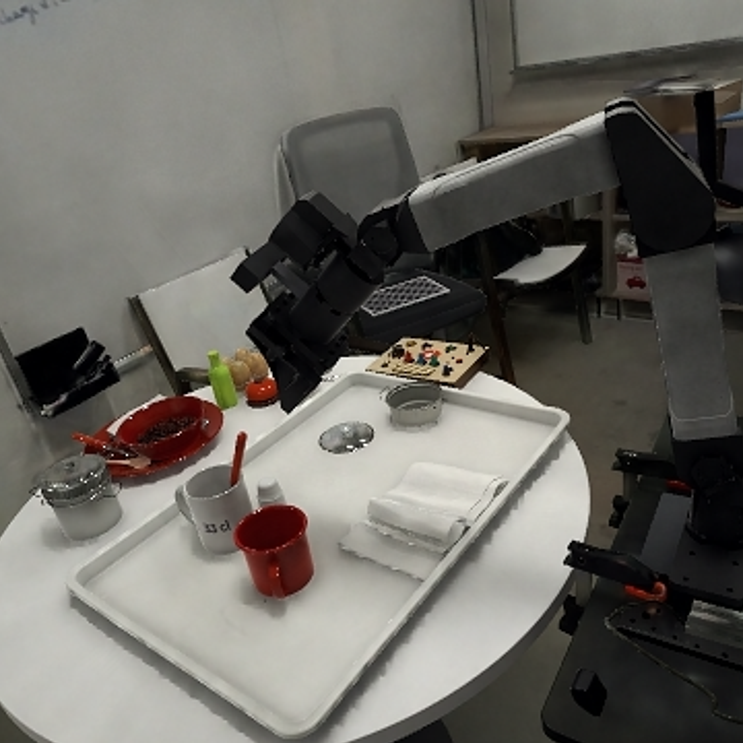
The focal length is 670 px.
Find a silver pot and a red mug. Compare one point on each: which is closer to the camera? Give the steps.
Silver pot: at (428, 401), depth: about 118.2 cm
Red mug: at (285, 539), depth: about 87.8 cm
Compare the depths: 87.8 < 118.2
Closer: red mug
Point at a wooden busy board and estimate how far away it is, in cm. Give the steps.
Position in the image: (450, 356)
Edges: (384, 353), (480, 369)
Apparent size = sqrt((480 - 384)^2 + (369 - 353)^2) = 97 px
Physical size: about 19.8 cm
Depth = focal length * physical size / apparent size = 670 * 19.8 / 97 = 136.8 cm
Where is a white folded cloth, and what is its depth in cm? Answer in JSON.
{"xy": [422, 500], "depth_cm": 90.1}
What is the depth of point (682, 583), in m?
0.673
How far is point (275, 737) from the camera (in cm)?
66.3
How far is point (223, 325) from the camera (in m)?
2.164
